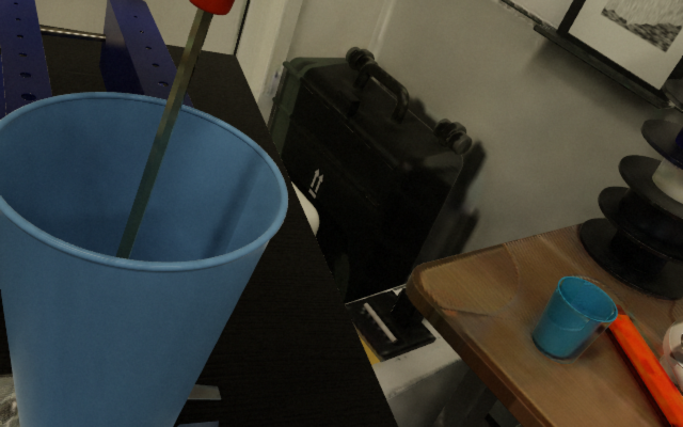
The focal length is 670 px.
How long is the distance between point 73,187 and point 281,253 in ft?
0.590

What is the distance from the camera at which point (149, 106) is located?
240 millimetres

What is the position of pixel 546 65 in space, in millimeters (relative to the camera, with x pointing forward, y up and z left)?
(1408, 313, -434)

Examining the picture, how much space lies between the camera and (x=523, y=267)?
98.5cm

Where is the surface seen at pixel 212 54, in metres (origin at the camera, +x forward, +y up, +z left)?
(0.602, 0.143, 0.116)

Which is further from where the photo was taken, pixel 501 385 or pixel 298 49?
pixel 298 49

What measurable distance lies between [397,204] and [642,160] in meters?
0.509

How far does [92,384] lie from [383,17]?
1665 millimetres

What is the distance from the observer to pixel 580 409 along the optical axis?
2.551 ft

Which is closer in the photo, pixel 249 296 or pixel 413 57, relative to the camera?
pixel 249 296

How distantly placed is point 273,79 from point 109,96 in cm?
148.1

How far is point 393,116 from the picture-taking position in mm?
1499

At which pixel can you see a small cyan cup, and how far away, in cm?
[554,336], 81.7 cm

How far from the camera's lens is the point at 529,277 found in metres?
0.969

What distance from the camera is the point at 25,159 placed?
0.712 feet

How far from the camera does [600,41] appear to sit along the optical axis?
1.279 m

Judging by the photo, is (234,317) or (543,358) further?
(543,358)

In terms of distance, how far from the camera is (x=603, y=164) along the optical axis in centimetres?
134.1
